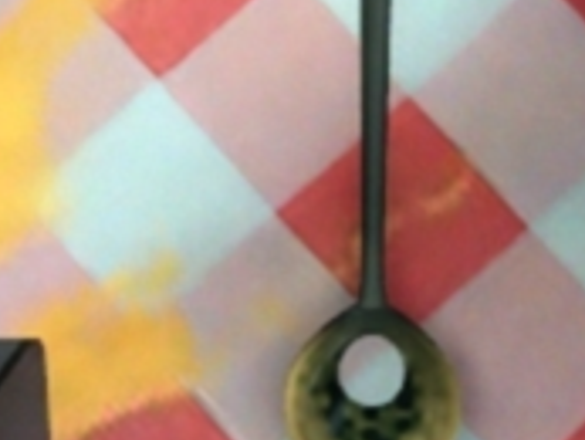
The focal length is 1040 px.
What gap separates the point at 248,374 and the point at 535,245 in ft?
0.231

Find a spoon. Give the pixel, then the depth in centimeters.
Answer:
(404,438), 23.0 centimeters

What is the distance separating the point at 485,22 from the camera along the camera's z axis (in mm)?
231

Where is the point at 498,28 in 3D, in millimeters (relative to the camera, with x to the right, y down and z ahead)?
(47, -43, 231)

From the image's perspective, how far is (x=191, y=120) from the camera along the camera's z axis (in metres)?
0.235

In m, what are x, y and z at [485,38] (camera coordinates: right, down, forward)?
(0.043, -0.041, 0.231)

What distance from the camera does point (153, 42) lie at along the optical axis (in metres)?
0.236

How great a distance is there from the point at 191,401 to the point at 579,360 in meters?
0.087

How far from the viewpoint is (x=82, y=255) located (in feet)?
0.775

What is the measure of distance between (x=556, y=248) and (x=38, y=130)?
12.0 cm

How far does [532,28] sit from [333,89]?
0.047 meters

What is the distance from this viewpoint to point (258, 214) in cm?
23.4

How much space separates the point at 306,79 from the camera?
0.768 feet

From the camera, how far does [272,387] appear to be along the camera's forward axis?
0.770 ft

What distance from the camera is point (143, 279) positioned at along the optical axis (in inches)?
9.28
